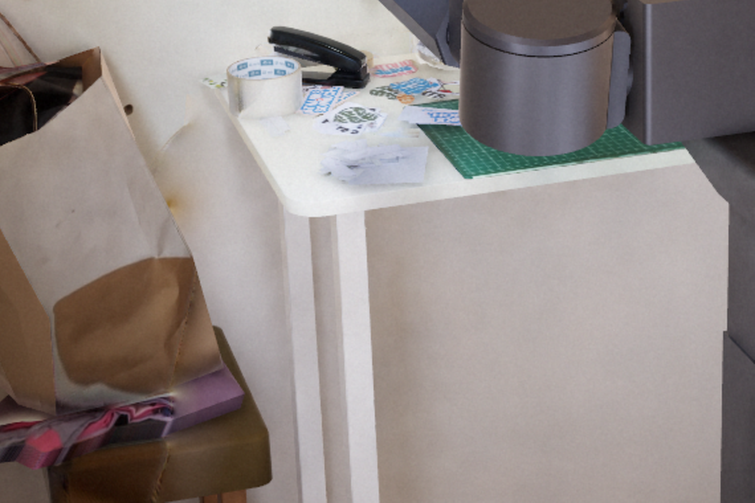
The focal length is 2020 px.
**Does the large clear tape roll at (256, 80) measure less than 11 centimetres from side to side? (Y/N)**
Y

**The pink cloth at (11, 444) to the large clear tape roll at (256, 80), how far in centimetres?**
around 46 centimetres

